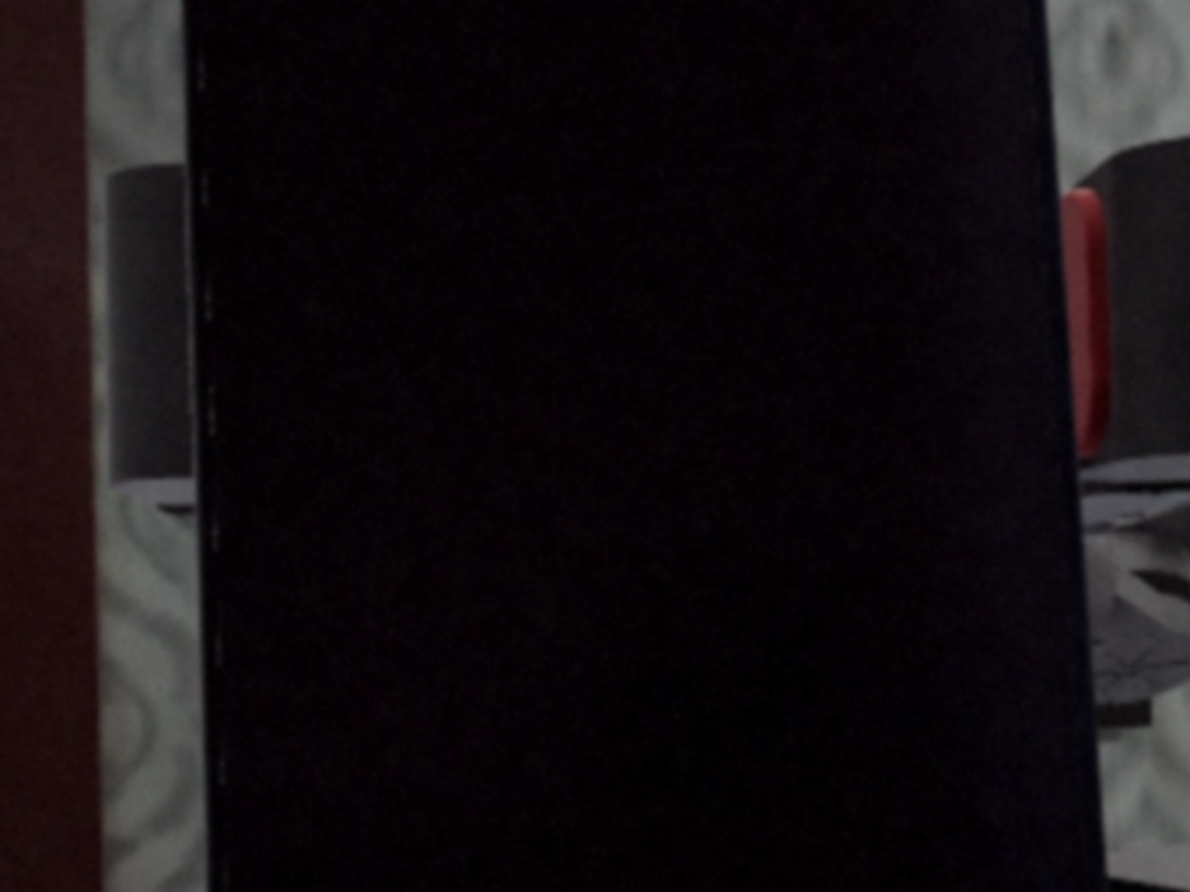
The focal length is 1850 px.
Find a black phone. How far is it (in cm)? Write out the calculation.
Location: (582, 61)
Endpoints: (196, 505), (1080, 479)
Apparent size = √((1080 − 196)² + (505 − 479)²) = 884 px
Actual size ≈ 7.2 cm
Depth = focal length × actual size / apparent size = 1850 × 7.2 / 884 = 15.1 cm
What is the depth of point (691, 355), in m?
0.151
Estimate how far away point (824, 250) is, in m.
0.152
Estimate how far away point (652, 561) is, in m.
0.150
